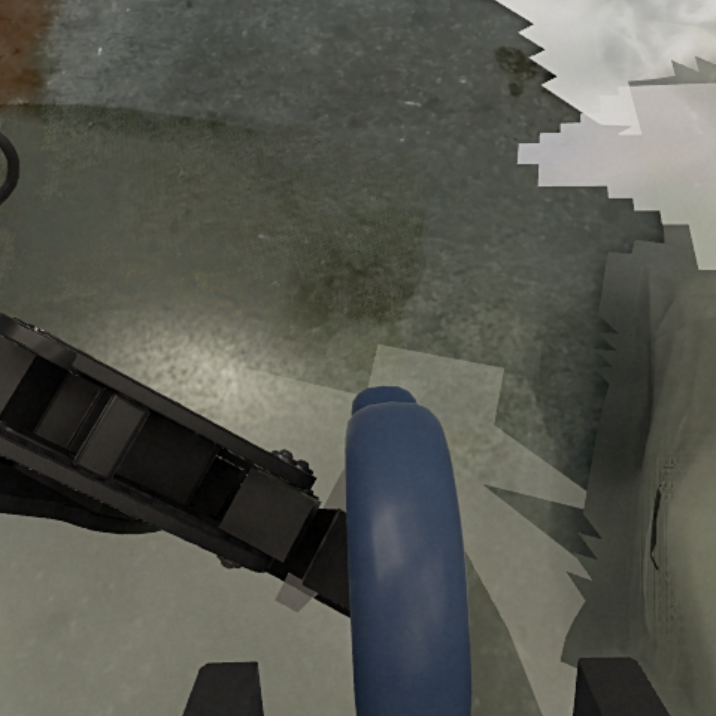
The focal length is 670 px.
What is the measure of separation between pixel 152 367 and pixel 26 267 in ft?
0.301

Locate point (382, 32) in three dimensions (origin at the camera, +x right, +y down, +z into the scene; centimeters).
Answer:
(1.5, -20.1, 42.6)

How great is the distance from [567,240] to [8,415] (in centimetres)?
31.9

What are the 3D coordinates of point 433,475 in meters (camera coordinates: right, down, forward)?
(0.009, 0.013, 0.075)

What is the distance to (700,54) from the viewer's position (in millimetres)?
387

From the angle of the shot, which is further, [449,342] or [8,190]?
[449,342]

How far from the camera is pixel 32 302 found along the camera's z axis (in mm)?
348

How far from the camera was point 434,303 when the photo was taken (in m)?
0.352

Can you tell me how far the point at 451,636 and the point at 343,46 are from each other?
1.363 feet

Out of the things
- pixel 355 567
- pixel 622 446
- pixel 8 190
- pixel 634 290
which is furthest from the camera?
pixel 634 290

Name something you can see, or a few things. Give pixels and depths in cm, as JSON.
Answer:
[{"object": "blue handled scissors", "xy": [397, 543], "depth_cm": 7.0}]

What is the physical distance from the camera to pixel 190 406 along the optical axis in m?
0.327

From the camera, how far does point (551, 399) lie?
13.06 inches

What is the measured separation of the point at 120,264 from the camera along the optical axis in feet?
1.173

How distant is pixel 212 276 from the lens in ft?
1.167

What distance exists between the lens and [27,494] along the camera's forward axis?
0.099 metres

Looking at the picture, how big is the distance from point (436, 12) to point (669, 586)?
1.195ft

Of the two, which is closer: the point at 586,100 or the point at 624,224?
the point at 624,224
